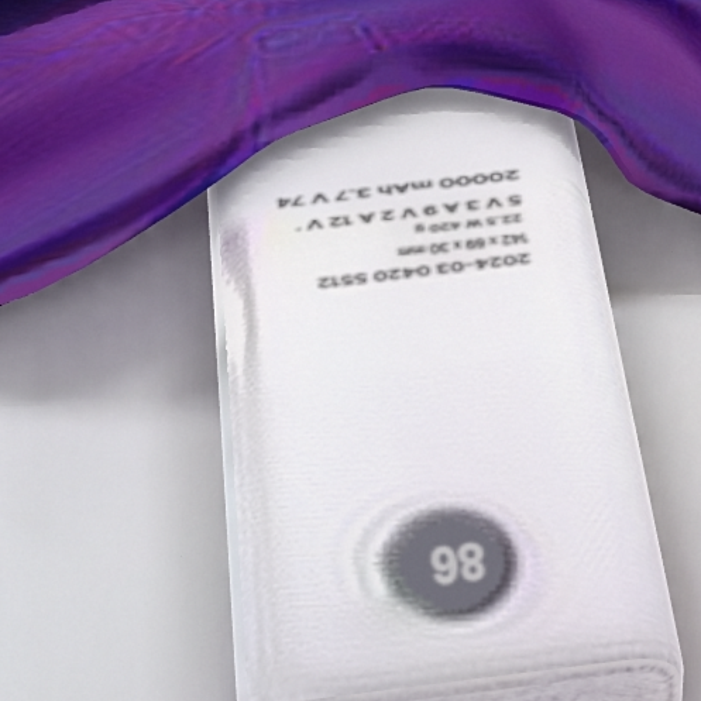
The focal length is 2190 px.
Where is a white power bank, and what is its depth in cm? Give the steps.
Position in the image: (360, 308)
Edge pixels: (223, 457), (630, 405)
Size in pixels = √((630 − 223)² + (457 − 405)²) = 410 px
True size ≈ 6.8 cm
Depth = focal length × true size ÷ size in pixels = 2190 × 6.8 ÷ 410 = 36.3 cm
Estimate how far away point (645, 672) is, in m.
0.335
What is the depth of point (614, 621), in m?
0.337
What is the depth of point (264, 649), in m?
0.338
